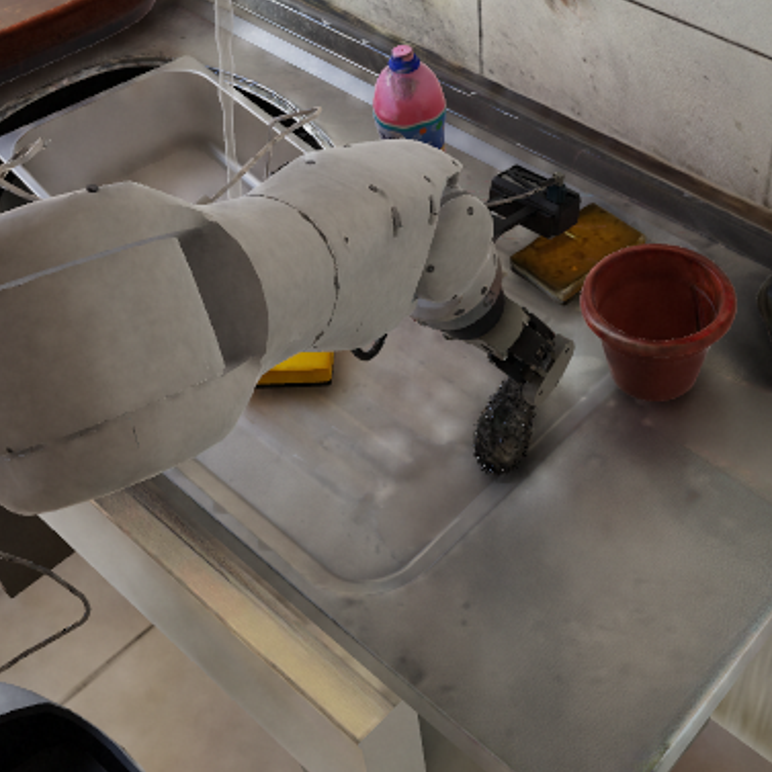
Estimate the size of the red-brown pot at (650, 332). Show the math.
Actual size ≈ 12.9 cm
Opposite edges: (610, 376), (691, 249)
Apparent size = √((691 - 610)² + (376 - 249)²) = 151 px
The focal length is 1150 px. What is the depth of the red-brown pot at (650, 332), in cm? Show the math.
Depth = focal length × actual size / apparent size = 1150 × 12.9 / 151 = 98.2 cm
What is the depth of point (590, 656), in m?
0.82
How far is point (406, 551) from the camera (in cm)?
90.4
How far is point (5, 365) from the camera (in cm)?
41.2
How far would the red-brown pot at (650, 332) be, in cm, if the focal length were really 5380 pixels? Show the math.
Depth = focal length × actual size / apparent size = 5380 × 12.9 / 151 = 459.6 cm
